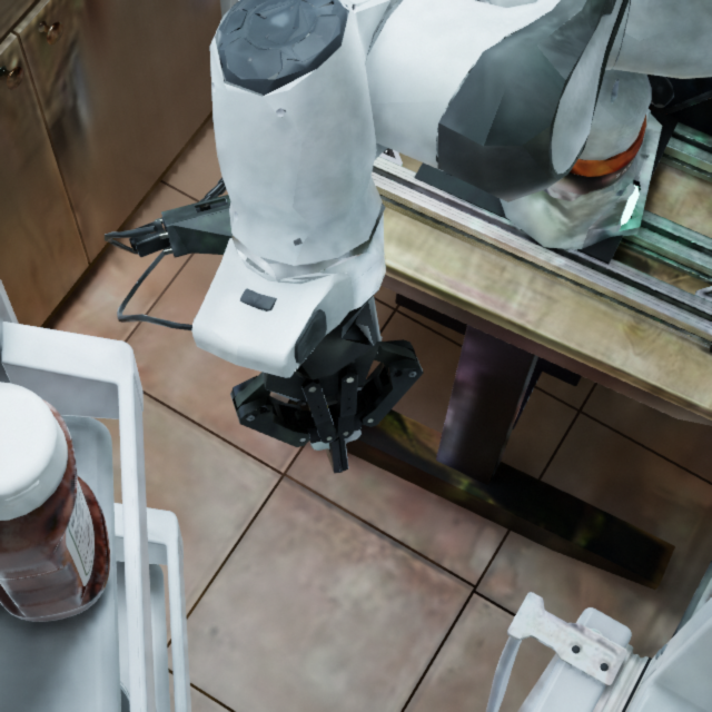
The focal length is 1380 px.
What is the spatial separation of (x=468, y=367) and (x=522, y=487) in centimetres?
39.0

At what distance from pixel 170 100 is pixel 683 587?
1.122m

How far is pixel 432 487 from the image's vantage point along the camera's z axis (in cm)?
214.7

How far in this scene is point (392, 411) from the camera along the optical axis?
2.139 meters

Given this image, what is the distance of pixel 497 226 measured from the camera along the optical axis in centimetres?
155.3

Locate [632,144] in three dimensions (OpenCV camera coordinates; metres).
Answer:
(0.280, -0.215, 1.396)

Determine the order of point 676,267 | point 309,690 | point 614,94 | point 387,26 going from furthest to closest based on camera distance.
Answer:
point 309,690, point 676,267, point 614,94, point 387,26

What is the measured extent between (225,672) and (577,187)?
0.998 meters

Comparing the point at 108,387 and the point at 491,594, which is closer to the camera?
the point at 108,387

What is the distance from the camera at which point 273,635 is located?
6.825 ft

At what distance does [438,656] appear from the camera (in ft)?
6.798

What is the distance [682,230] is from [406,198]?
31.1 centimetres

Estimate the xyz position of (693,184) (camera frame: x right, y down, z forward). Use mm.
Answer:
(394, -201, 1607)

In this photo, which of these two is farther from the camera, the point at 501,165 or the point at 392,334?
the point at 392,334

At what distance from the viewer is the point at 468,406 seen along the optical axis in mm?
1873

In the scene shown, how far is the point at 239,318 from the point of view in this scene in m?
0.773

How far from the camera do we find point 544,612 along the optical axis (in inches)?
39.87

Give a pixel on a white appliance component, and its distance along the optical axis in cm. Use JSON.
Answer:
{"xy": [596, 645], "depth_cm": 100.4}
